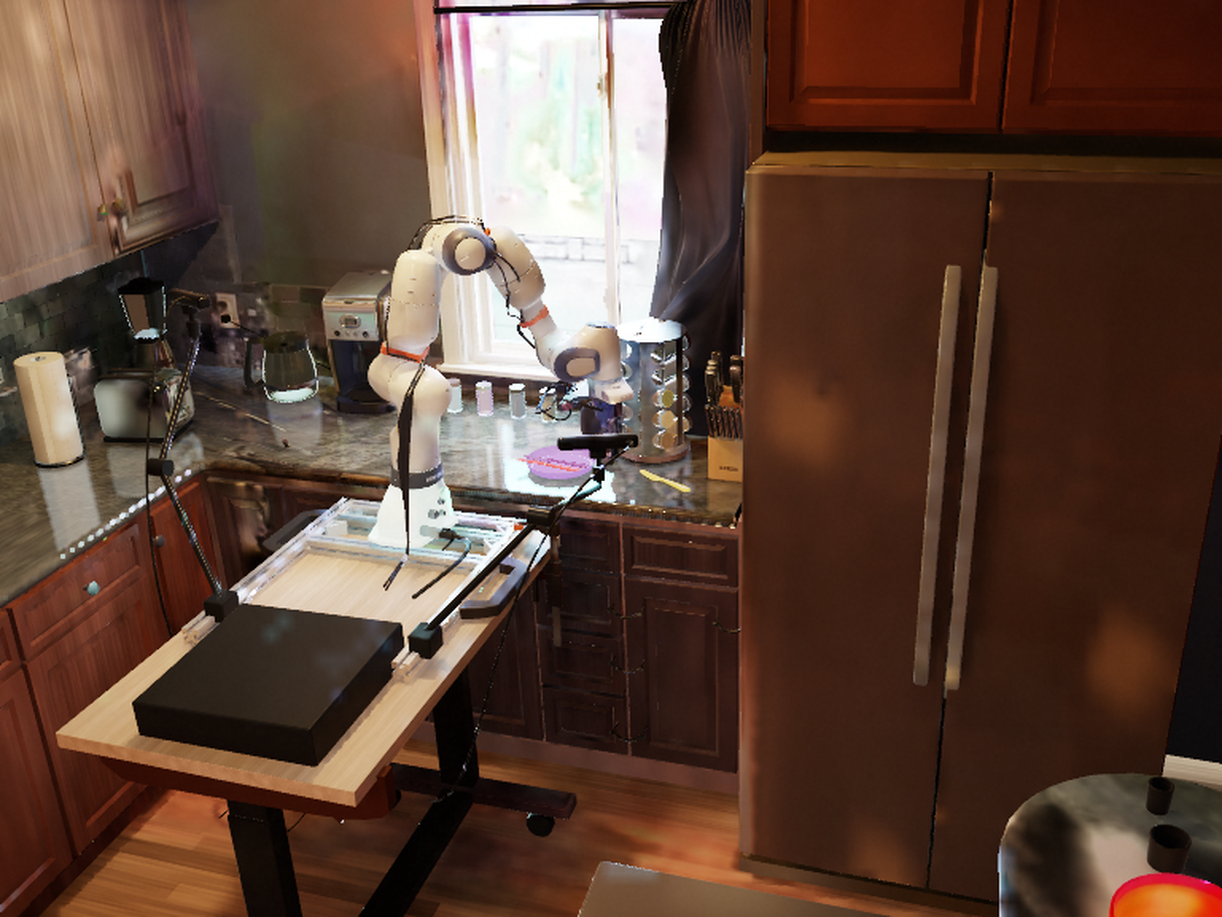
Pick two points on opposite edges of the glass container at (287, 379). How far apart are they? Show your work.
Physical span ~ 22.5 cm
Opposite edges: (243, 370), (316, 370)
Apparent span = 316 - 243 = 73 px
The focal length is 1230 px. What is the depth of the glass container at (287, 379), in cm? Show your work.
Depth = focal length * physical span / apparent span = 1230 * 22.5 / 73 = 379.1 cm
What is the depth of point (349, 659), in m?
2.278
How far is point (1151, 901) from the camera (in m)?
1.437
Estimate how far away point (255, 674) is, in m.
2.248
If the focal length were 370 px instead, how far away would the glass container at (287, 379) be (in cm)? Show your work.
Depth = focal length * physical span / apparent span = 370 * 22.5 / 73 = 114.0 cm
